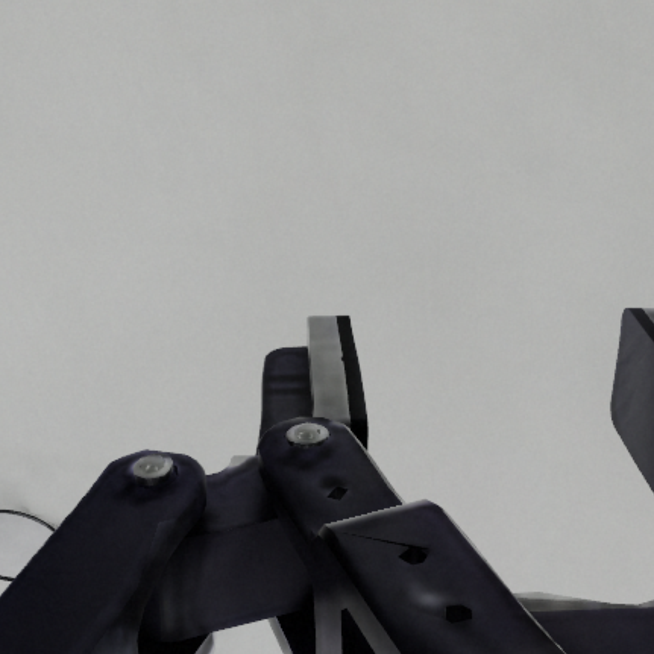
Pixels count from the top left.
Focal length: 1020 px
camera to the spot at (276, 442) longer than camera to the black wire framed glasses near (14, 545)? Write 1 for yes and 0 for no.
0
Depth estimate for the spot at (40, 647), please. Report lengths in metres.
Around 0.091 m.
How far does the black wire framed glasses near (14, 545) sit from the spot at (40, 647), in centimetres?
Around 39.1 cm.
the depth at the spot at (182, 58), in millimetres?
Around 448 mm.
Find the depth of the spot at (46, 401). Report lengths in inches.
Around 18.7 in.
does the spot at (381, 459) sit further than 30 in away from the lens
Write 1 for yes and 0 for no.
0
